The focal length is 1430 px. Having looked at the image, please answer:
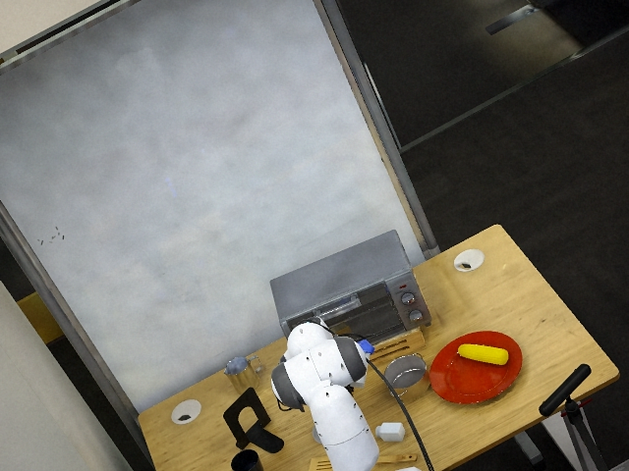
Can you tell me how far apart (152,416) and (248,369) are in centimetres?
33.8

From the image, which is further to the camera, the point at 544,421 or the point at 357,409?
the point at 544,421

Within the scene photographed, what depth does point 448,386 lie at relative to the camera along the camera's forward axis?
382.1 centimetres

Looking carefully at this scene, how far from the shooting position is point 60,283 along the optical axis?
3932 millimetres

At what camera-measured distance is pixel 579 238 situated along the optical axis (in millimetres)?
5325

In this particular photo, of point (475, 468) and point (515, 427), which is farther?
point (475, 468)

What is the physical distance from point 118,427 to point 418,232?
1.794m

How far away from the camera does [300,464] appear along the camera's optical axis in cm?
381.8

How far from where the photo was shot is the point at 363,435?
312.9 centimetres

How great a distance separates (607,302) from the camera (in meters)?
5.028

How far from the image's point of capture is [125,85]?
371.4cm

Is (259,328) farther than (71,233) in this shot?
Yes

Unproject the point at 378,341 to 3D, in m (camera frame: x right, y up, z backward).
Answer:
(0.178, -0.295, -3.945)

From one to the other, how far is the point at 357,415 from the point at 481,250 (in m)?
1.184

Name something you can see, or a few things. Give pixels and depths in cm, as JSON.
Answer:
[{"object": "red plate", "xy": [468, 381], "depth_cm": 381.7}, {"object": "yellow corn toy", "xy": [493, 353], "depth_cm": 379.8}, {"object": "white container", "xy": [393, 430], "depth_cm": 373.6}, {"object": "wooden slotted box", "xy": [410, 336], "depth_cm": 394.5}, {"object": "metal bookend", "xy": [262, 435], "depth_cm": 394.5}, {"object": "wooden spatula", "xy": [399, 458], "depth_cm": 369.5}]

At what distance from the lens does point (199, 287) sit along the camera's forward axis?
160.99 inches

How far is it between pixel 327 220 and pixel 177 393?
679mm

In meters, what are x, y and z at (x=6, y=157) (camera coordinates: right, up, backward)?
(-0.799, 0.203, -3.700)
